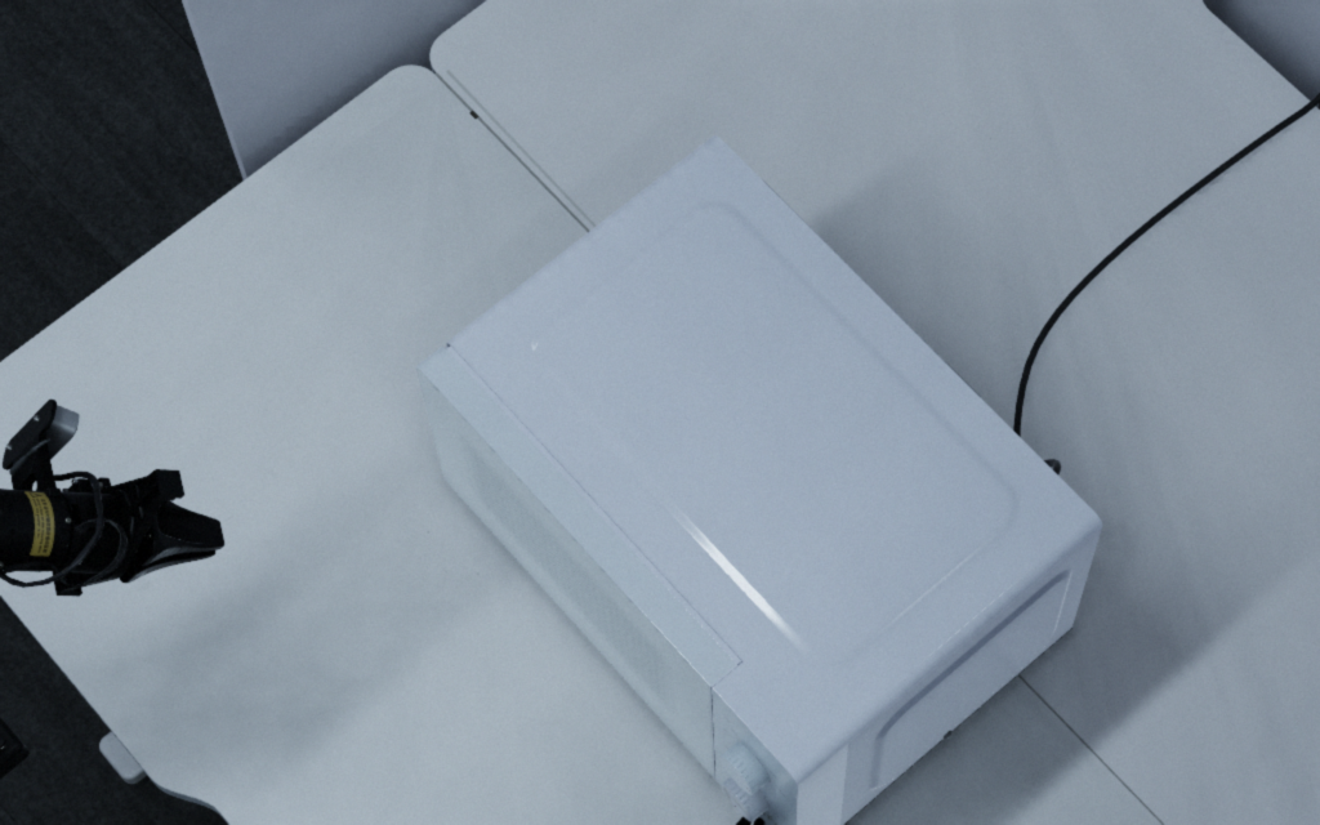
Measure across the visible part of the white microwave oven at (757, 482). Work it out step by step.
Real size ≈ 48.8 cm
Edge pixels: (557, 256), (967, 719)
Size in pixels = √((967 − 557)² + (719 − 256)²) = 618 px
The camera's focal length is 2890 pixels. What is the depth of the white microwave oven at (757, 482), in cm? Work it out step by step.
Depth = focal length × real size / size in pixels = 2890 × 48.8 / 618 = 228.2 cm
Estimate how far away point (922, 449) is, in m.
2.207
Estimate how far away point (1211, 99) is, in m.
2.614
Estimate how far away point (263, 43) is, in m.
2.518
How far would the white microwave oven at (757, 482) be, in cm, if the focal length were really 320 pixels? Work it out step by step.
Depth = focal length × real size / size in pixels = 320 × 48.8 / 618 = 25.3 cm
